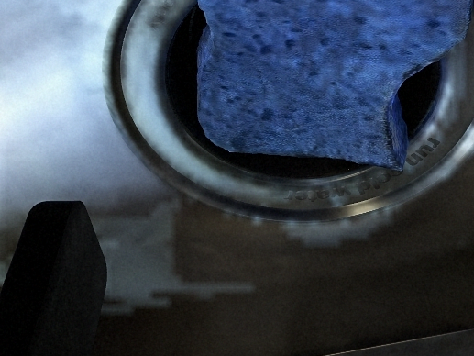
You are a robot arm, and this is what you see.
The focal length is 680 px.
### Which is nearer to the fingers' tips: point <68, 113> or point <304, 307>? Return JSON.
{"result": "point <68, 113>"}

